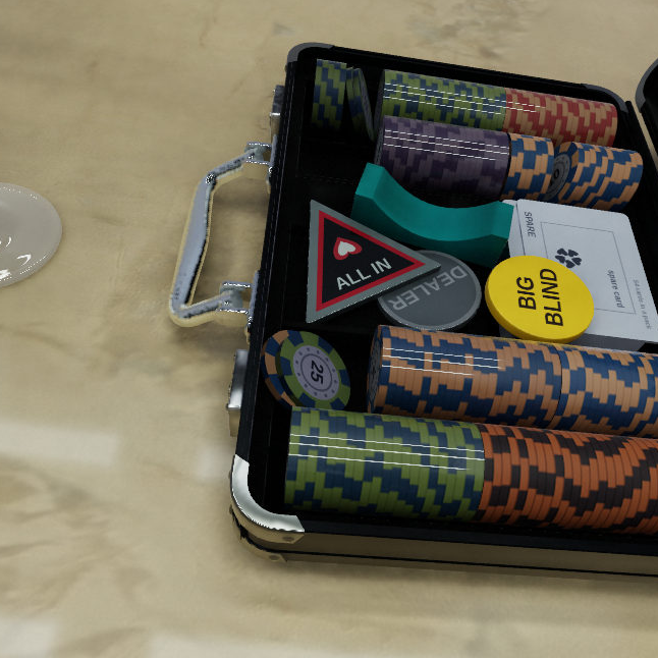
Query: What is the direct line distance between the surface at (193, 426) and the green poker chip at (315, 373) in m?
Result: 0.057
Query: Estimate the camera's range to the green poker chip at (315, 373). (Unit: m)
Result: 0.251
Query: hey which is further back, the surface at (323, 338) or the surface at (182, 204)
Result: surface at (182, 204)
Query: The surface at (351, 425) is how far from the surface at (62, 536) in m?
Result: 0.117
